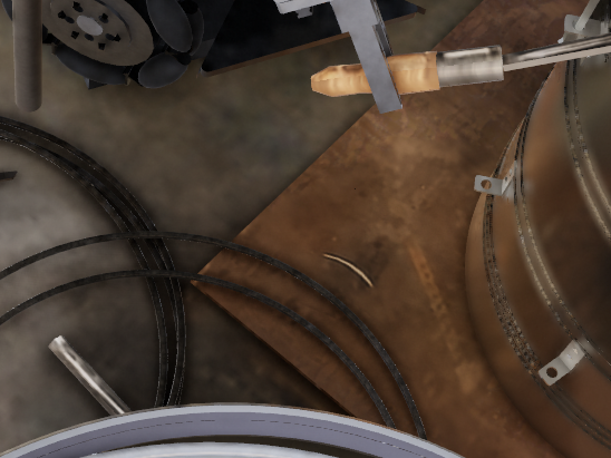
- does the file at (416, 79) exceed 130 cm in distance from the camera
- Nope.
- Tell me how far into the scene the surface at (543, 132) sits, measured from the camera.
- Somewhere near 105.8 cm.
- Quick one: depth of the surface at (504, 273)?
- About 114.4 cm from the camera.
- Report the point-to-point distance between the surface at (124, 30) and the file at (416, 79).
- About 46.0 cm, straight-line.
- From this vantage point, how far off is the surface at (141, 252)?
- It's 121.7 cm away.
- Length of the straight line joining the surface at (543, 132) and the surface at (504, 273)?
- Just about 13.7 cm.
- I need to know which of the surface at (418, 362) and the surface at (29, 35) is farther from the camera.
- The surface at (418, 362) is farther.
